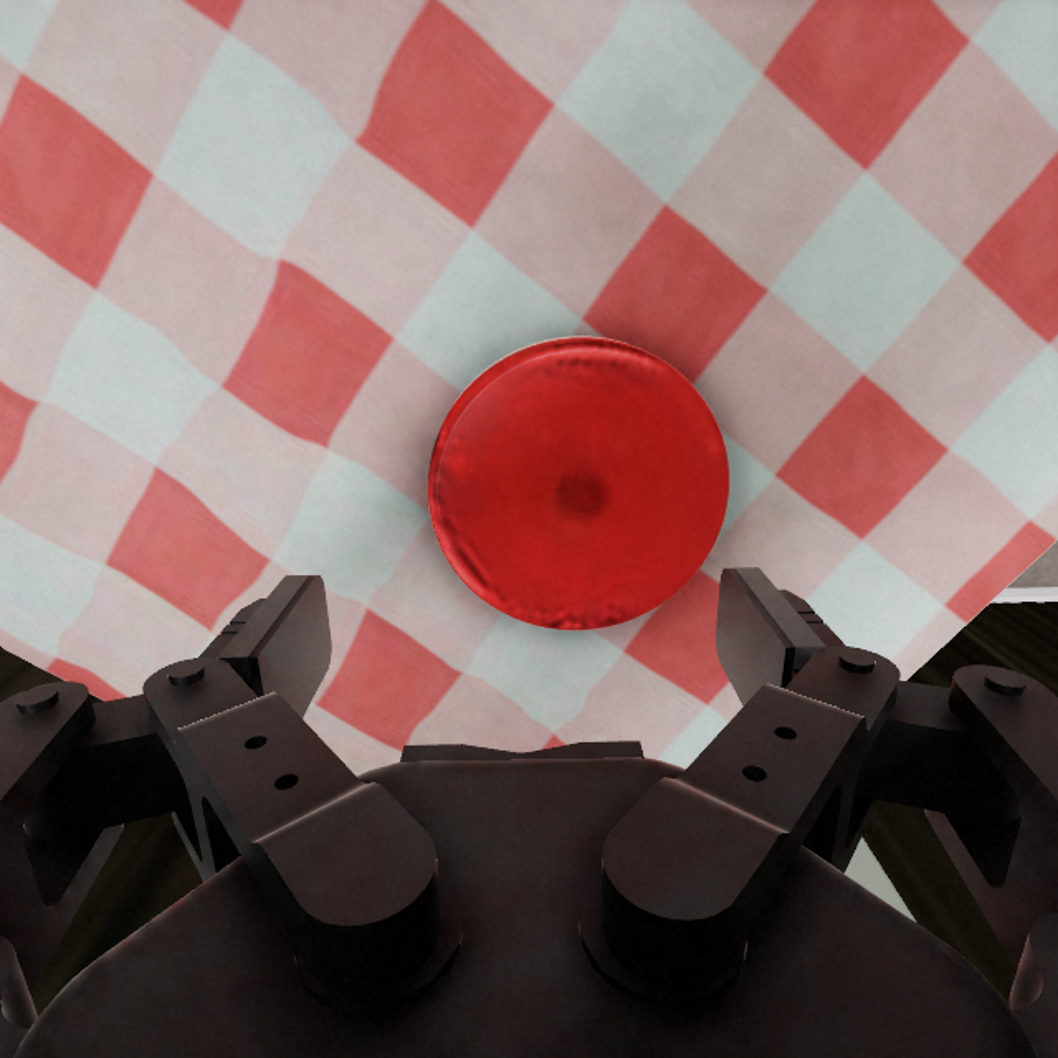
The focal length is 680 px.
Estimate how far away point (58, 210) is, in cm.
19.9
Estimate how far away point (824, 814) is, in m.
0.084
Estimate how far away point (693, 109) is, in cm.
19.3
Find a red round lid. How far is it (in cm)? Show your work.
Position in the image: (629, 514)
Edge pixels: (426, 482), (729, 482)
Size in pixels = 729 - 426 = 303 px
Physical size ~ 9.6 cm
Distance = focal length * physical size / size in pixels = 680 * 9.6 / 303 = 21.5 cm
